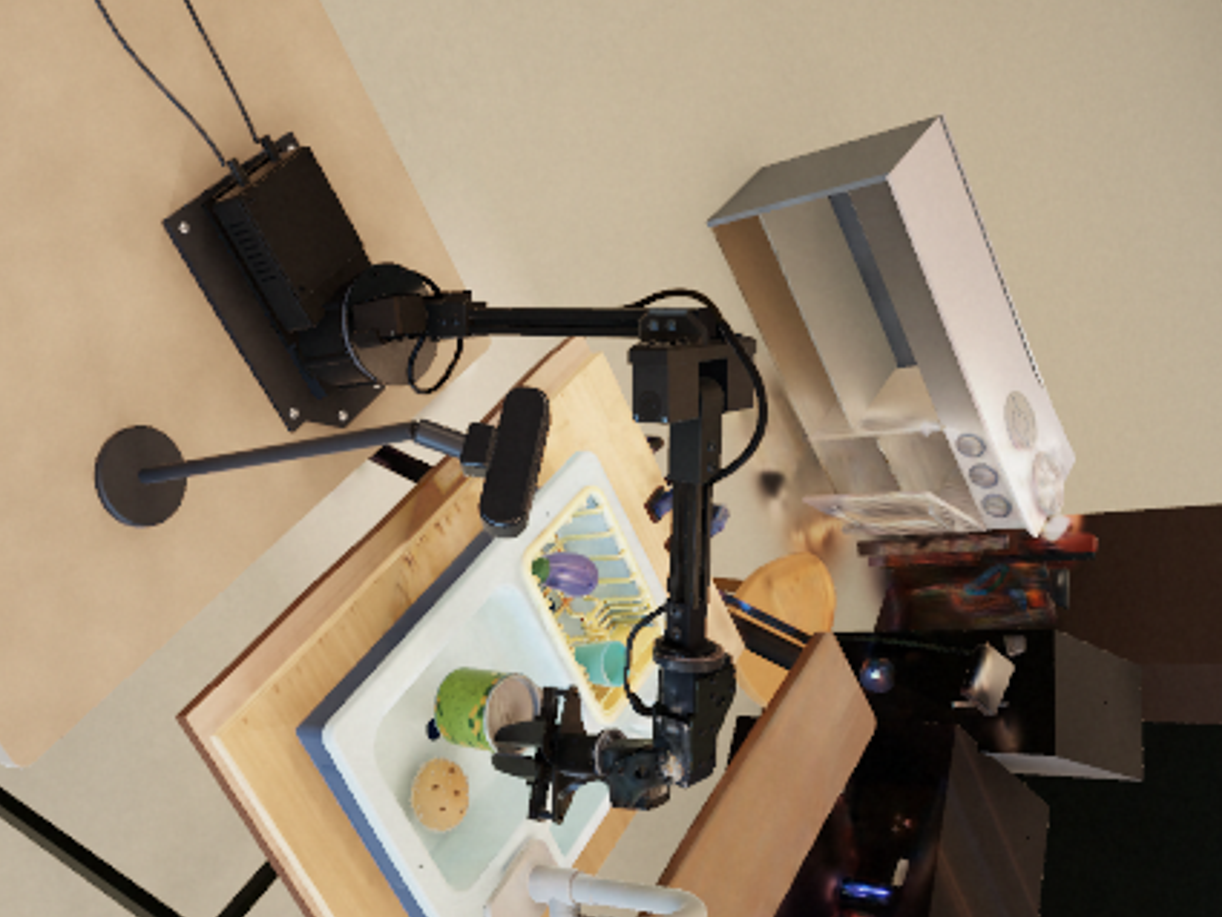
Query: How broad is the open rectangular box near column 887, row 202 (mm)?
Result: 510
Query: What's your best estimate of how long the open rectangular box near column 887, row 202 is (mm)?
Result: 854
Query: From the camera, how far is the purple eggplant near column 567, row 576 (mm)?
Result: 1207
